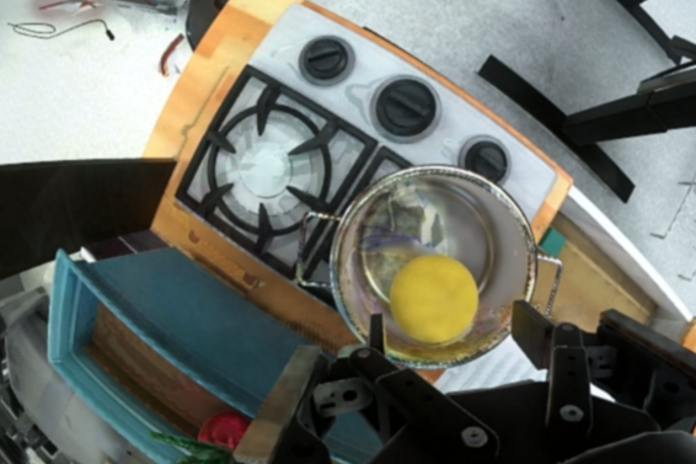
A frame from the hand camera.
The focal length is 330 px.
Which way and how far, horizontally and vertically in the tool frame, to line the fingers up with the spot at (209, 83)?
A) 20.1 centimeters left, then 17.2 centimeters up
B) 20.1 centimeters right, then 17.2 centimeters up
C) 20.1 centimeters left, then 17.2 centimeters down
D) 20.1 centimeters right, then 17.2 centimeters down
A
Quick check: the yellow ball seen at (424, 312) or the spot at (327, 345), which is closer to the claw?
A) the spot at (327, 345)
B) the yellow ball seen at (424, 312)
B
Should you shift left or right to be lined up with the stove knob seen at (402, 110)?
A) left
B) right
A
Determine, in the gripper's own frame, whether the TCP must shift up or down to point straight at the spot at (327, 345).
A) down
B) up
A
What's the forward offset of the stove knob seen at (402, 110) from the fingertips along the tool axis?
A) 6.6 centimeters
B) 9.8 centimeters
B
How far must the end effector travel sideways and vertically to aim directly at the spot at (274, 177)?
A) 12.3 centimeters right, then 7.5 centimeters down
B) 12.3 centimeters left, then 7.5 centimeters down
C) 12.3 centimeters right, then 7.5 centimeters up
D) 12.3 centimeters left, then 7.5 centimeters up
D
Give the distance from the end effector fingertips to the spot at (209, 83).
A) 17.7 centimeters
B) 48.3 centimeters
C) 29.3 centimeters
C
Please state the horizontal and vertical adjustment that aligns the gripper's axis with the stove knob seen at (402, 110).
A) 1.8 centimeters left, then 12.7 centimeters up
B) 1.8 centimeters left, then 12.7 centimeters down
A
